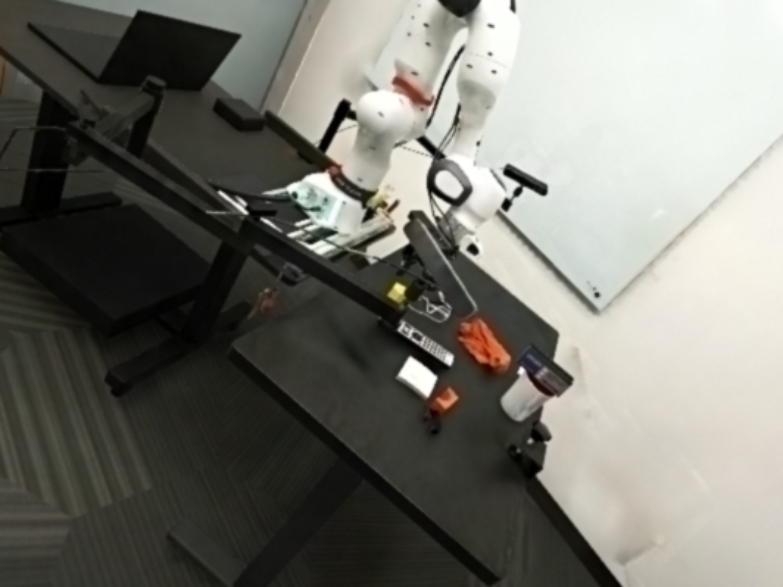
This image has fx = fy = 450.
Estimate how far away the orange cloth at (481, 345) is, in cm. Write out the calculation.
Actual size ~ 17.9 cm
Opposite edges: (464, 322), (503, 373)
Size in the image = sqrt((503 - 464)**2 + (373 - 322)**2) = 64 px
Depth = focal length * actual size / size in the image = 450 * 17.9 / 64 = 125.9 cm
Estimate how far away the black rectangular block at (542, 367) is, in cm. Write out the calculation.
Actual size ~ 13.3 cm
Opposite edges: (523, 351), (568, 389)
Size in the image = sqrt((568 - 523)**2 + (389 - 351)**2) = 59 px
Depth = focal length * actual size / size in the image = 450 * 13.3 / 59 = 101.4 cm
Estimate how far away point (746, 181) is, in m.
1.59
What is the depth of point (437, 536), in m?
0.74
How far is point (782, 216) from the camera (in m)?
1.54
